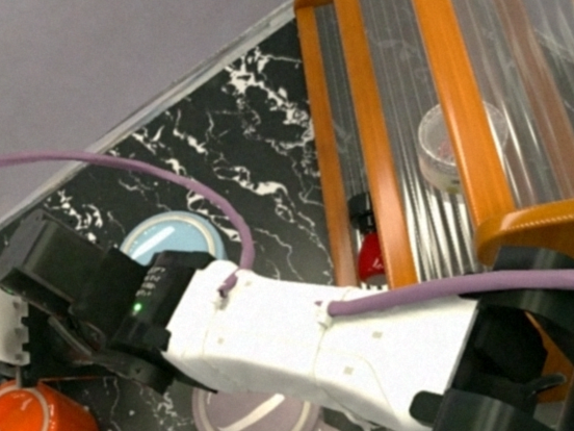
Q1. How far apart are the clear plastic container at (437, 183) and point (344, 264) in real space, point to point? Give it in cm.
A1. 17.3 cm.

Q2. How far apart are point (206, 162) and point (106, 398) in real space, point to point? Give it in cm.
A2. 27.9 cm.

Q3. How far apart are point (355, 212) and point (244, 326) in real space, point to point? Give it in cm.
A3. 31.8 cm.

Q4. How far apart are point (207, 146) and point (445, 283) in real space, point to point? Give it in cm.
A4. 54.4 cm.

Q5. Is point (106, 398) nearer than 30 cm to the camera or not?
A5. No.

Q6. Please tell me the depth of the clear plastic container at (437, 183) as seen from the camera. Give it in cm.
A6. 50.6 cm.

